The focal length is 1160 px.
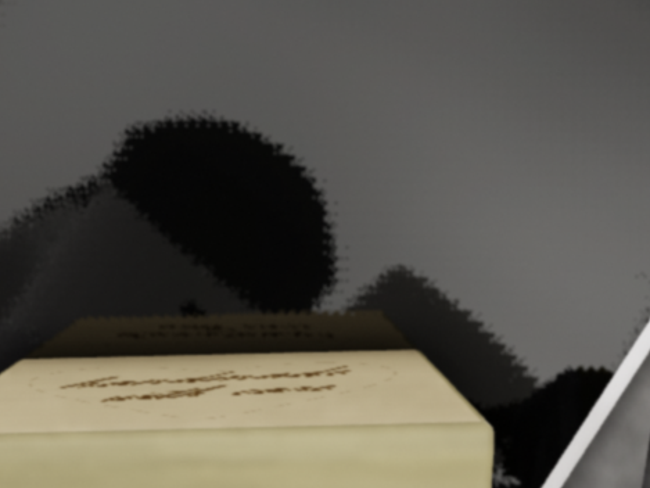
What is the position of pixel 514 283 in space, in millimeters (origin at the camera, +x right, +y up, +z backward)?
(24, -5, -151)

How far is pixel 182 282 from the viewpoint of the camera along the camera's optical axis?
14.9cm

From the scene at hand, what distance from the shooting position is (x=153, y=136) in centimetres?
14.8

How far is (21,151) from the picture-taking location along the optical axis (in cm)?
14.7

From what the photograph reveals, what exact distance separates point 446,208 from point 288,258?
2.1 cm

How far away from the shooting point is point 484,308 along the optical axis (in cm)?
15.1

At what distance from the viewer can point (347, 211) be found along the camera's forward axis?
150mm

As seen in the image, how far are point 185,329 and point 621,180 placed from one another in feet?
0.194

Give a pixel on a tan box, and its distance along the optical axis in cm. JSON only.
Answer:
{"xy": [230, 480], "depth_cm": 10.3}

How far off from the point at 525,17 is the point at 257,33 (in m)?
0.034

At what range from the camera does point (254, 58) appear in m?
0.148

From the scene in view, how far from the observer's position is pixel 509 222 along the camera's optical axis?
15.1 centimetres

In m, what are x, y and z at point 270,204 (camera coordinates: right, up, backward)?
(-0.007, 0.005, -0.149)

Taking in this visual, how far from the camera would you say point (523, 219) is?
151 millimetres

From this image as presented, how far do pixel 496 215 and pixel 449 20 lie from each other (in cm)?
2.6
